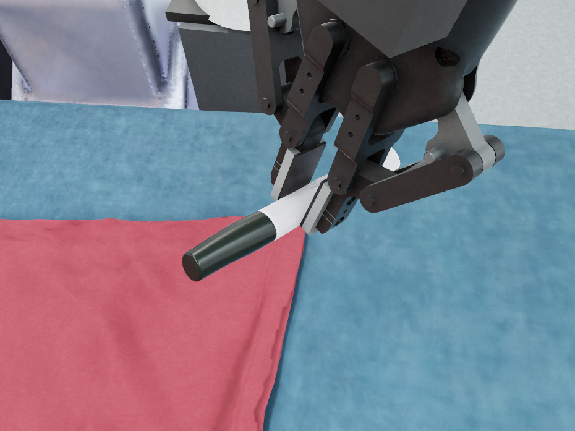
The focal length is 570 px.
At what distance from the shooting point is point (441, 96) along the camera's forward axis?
204mm

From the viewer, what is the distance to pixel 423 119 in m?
0.216

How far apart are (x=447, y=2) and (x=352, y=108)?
95 mm

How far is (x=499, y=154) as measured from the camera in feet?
0.713

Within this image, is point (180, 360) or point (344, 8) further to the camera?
point (180, 360)

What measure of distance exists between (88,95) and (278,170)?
564 mm

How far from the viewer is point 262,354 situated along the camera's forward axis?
371 mm

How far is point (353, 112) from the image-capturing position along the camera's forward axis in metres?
0.228

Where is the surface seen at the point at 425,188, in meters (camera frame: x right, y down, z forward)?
(0.054, -0.011, 0.224)

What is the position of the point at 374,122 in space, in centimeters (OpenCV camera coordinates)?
(3.5, -3.7, 22.7)

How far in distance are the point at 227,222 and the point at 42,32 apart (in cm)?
42.5

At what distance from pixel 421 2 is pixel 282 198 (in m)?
0.176

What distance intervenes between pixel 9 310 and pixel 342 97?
0.301m

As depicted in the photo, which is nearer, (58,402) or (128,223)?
(58,402)

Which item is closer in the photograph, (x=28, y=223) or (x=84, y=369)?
(x=84, y=369)

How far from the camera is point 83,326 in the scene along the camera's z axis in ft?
1.276

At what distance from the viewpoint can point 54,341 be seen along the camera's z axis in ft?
1.259

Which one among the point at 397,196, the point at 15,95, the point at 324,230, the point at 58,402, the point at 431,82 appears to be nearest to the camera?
the point at 431,82

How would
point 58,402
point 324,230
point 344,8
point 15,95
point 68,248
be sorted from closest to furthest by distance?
point 344,8
point 324,230
point 58,402
point 68,248
point 15,95

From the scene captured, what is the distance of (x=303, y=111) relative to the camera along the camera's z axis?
24.9 centimetres

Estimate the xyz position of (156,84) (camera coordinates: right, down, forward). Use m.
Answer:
(-0.172, -0.172, 0.747)

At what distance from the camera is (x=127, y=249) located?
1.397 feet

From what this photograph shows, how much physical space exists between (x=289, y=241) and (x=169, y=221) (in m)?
0.094
